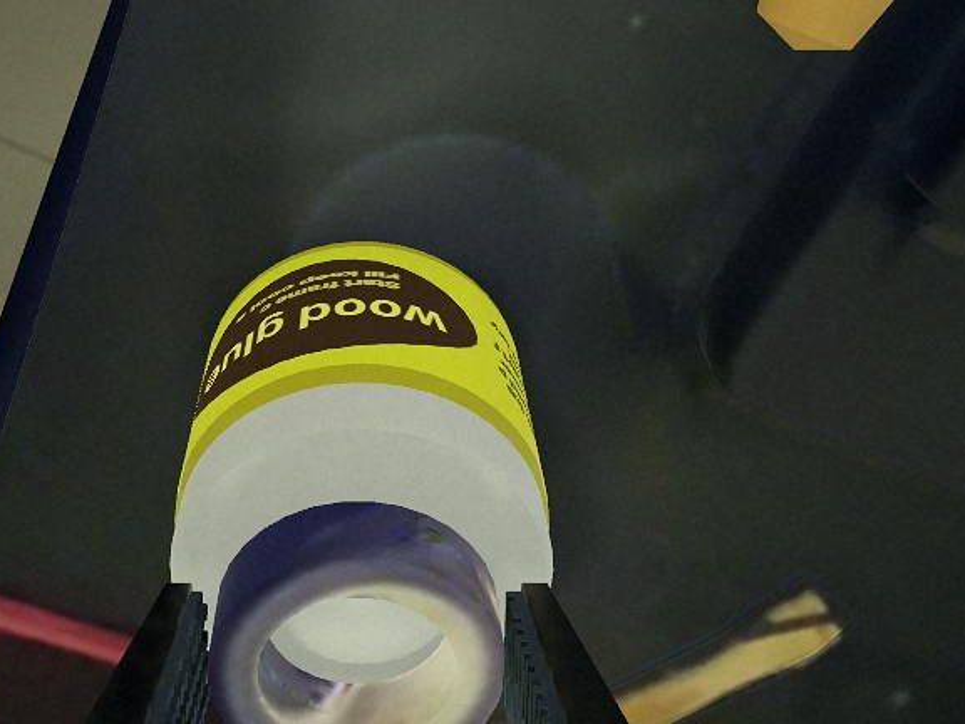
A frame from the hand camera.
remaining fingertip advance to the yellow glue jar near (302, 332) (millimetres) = 38
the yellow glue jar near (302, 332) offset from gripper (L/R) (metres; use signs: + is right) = -0.01
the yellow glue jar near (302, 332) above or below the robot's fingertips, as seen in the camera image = above
